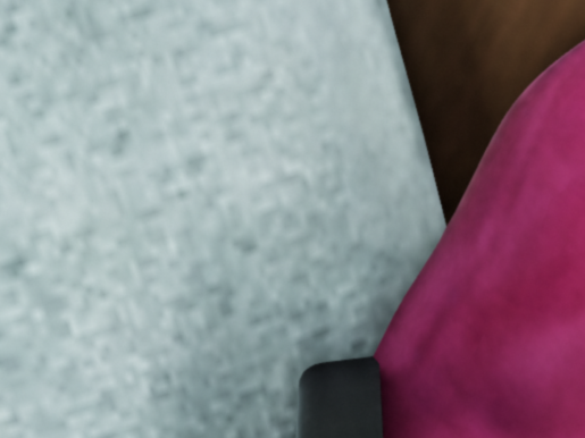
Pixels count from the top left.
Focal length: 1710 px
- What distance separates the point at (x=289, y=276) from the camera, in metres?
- 0.153 m
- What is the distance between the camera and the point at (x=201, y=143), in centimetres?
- 14.8 cm
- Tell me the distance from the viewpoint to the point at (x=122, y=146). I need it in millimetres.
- 147 mm
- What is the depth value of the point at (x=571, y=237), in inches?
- 5.5 in
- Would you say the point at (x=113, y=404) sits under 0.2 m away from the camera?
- yes
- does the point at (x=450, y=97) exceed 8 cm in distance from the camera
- yes
